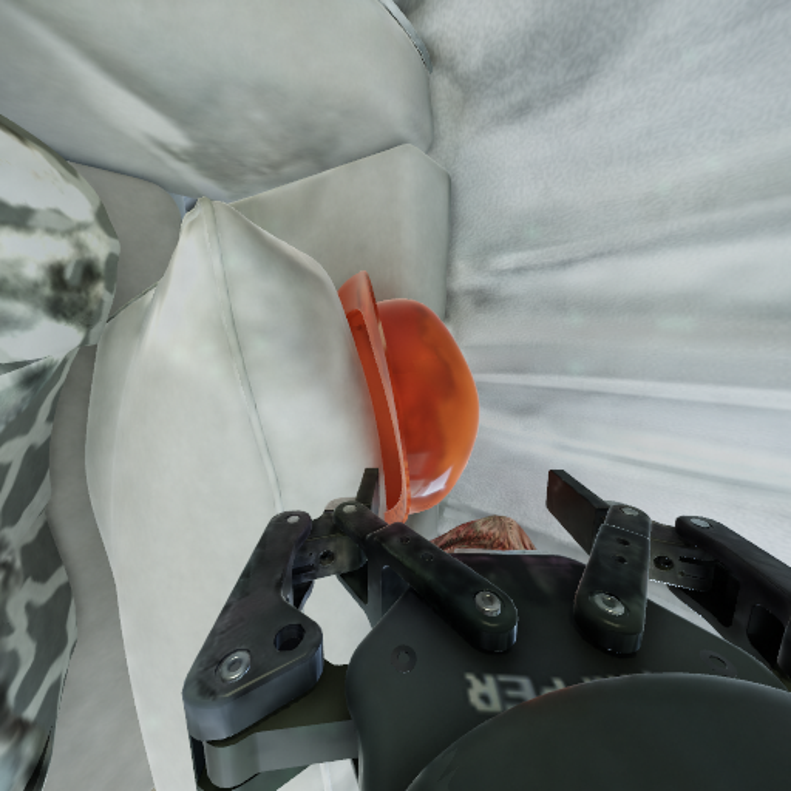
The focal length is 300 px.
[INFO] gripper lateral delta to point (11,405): left by 35.4 cm
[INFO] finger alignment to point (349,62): left by 7.5 cm, up by 30.6 cm
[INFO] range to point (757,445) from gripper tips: 29.5 cm
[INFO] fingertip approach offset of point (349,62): 13.7 cm
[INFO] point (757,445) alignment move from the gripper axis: right by 27.8 cm, down by 1.5 cm
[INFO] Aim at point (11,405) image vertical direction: up
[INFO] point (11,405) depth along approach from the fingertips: 7.9 cm
